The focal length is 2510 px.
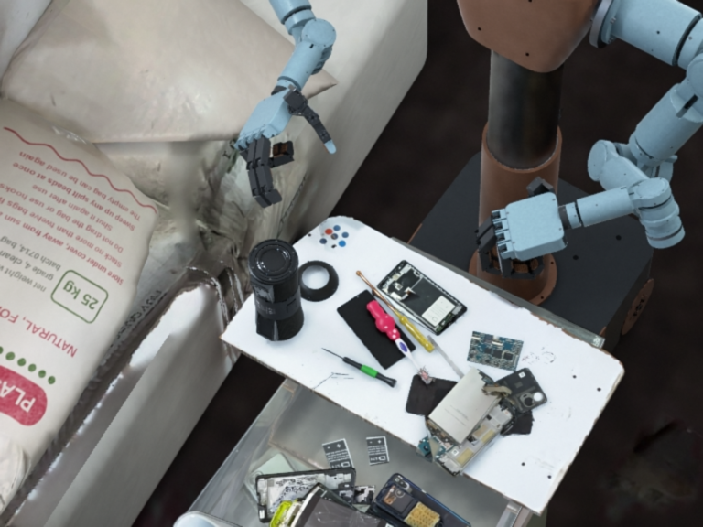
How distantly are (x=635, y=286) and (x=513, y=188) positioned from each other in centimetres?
62.8

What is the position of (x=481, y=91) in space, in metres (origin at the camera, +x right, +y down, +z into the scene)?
(0.313, -0.412, 6.019)

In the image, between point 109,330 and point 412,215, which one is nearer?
point 109,330

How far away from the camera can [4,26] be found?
16.849 feet

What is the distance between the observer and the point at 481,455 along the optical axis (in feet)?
14.29

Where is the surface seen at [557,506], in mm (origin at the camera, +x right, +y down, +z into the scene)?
(454, 534, 5516)

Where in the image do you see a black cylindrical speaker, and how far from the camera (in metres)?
(277, 301), 4.321 metres

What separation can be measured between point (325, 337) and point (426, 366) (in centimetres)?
18.8

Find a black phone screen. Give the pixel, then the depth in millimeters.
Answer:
(366,329), 4469 millimeters

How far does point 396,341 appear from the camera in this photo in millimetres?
4447

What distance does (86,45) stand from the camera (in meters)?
5.31

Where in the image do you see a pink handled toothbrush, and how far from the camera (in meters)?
[386,320], 4.455 meters

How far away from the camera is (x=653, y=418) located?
5.61 meters

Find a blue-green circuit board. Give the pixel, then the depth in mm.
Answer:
(504, 347), 4449 mm

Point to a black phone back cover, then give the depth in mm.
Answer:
(524, 398), 4398 mm

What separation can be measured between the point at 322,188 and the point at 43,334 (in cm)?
99.5

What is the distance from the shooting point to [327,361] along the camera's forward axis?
4.45m

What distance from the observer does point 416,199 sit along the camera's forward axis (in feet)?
19.31

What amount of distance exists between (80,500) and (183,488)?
1.761 ft

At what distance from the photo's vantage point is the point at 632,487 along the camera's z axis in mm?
5533

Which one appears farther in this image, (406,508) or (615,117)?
(615,117)
